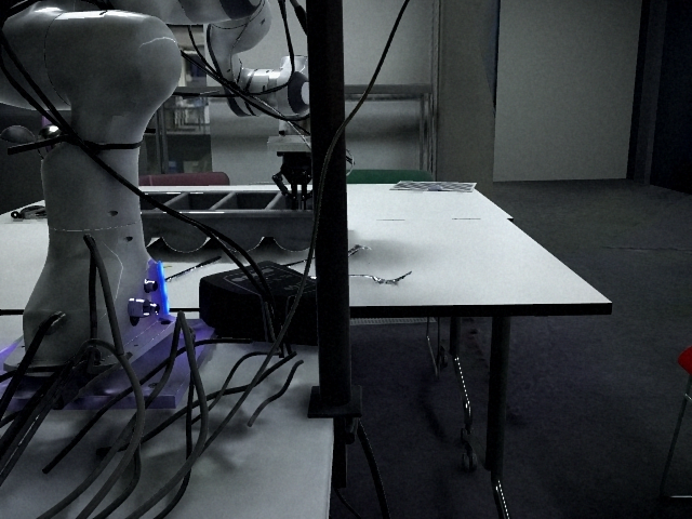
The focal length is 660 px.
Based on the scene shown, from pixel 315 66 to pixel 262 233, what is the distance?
0.850 meters

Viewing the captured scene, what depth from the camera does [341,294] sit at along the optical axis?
66.3 cm

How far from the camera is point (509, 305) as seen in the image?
109.6 centimetres

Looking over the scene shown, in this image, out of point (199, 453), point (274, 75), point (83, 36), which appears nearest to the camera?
point (199, 453)

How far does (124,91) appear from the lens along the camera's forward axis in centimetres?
72.5

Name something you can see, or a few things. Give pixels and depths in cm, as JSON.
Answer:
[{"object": "red chair", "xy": [687, 363], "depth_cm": 159.1}]

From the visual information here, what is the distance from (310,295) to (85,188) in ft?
0.986

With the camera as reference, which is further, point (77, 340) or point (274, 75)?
point (274, 75)

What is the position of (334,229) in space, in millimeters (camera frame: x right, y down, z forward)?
(-11, -29, 646)

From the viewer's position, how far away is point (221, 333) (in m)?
0.894

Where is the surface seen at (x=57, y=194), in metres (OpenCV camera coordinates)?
(-0.336, -0.076, 0.765)

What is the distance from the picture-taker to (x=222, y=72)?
132.2 cm

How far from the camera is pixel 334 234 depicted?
64.7 cm

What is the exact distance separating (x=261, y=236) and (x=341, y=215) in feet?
2.680

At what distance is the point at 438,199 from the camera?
216.1cm

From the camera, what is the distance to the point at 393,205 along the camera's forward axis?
205.1 cm

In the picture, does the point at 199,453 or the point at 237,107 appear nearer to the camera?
the point at 199,453

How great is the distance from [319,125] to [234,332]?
14.18 inches
